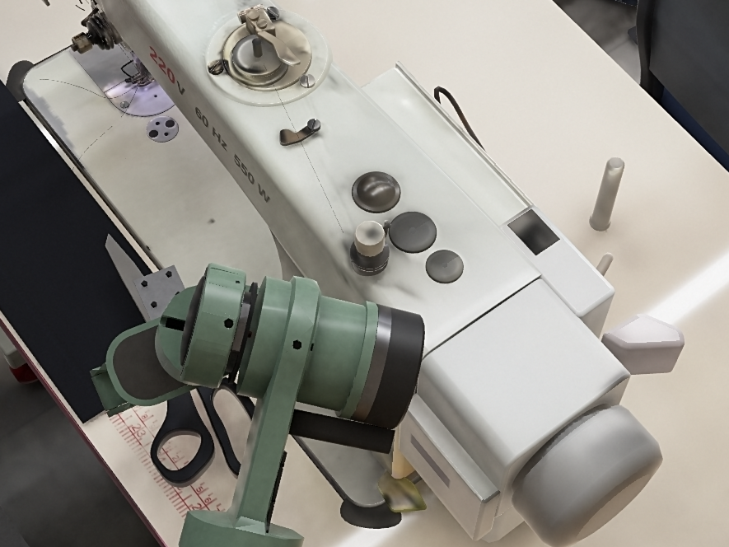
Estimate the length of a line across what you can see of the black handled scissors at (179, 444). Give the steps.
Actual size: about 5.1 cm
Opposite edges: (166, 416), (196, 480)
Size in the image = sqrt((196 - 166)^2 + (480 - 416)^2) = 71 px
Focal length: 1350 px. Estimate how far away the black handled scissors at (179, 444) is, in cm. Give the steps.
Distance from the camera = focal length * actual size / size in the image = 1350 * 5.1 / 71 = 97.0 cm
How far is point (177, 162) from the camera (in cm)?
108.1
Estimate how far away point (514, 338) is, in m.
0.784
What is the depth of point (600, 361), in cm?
78.1
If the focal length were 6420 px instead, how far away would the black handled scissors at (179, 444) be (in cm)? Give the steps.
Distance from the camera = focal length * actual size / size in the image = 6420 * 5.1 / 71 = 461.2 cm
